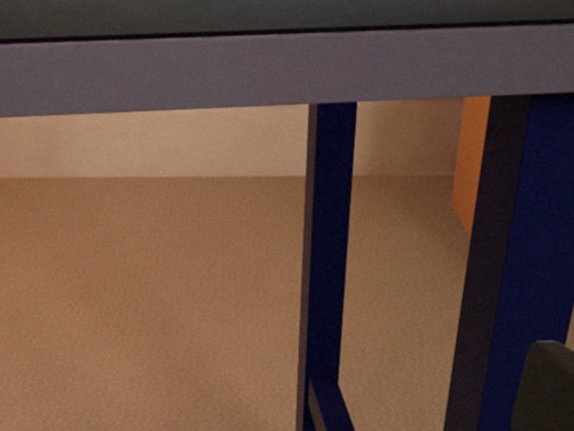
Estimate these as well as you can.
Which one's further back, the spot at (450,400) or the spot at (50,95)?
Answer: the spot at (450,400)
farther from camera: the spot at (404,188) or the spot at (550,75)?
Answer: the spot at (404,188)
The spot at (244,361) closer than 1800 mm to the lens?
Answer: yes
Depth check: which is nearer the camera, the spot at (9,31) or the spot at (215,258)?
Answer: the spot at (9,31)
